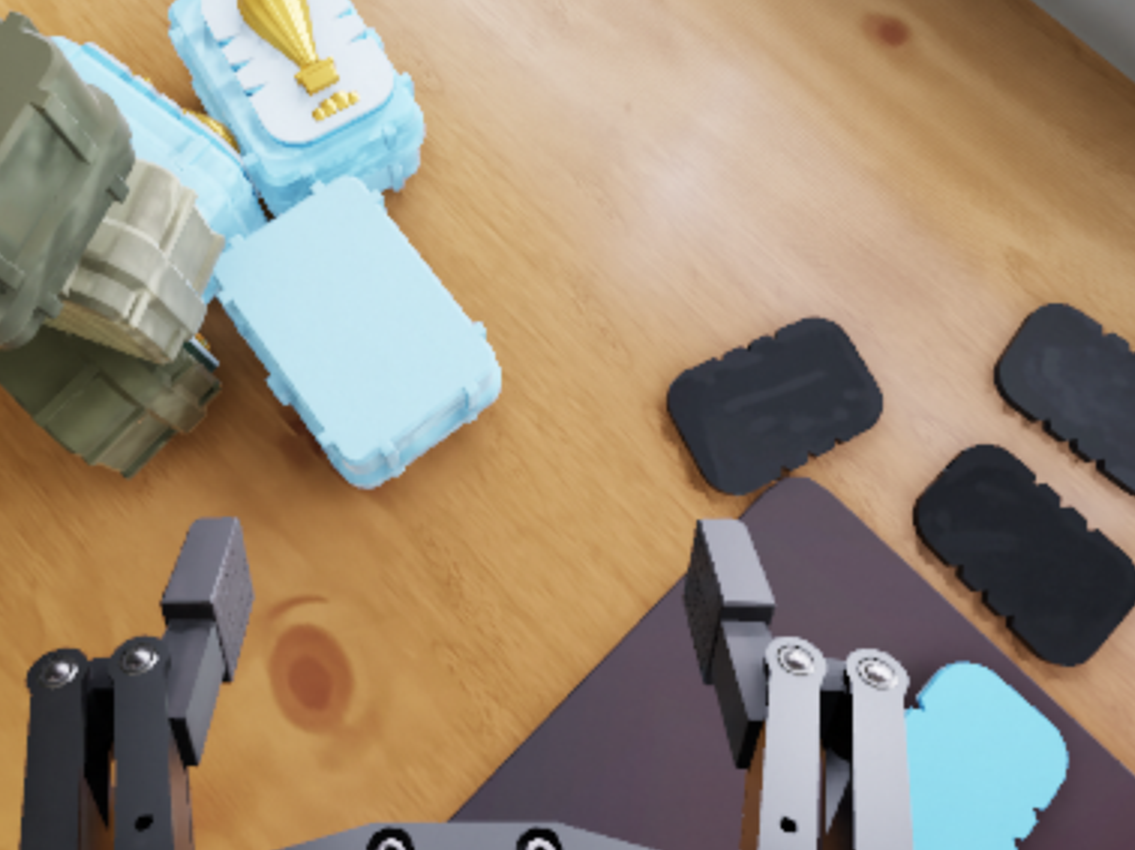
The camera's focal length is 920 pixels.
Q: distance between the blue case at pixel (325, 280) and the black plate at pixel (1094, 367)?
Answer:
about 0.301 m
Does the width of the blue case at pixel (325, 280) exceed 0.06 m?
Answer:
yes
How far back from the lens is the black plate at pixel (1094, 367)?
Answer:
about 0.361 m
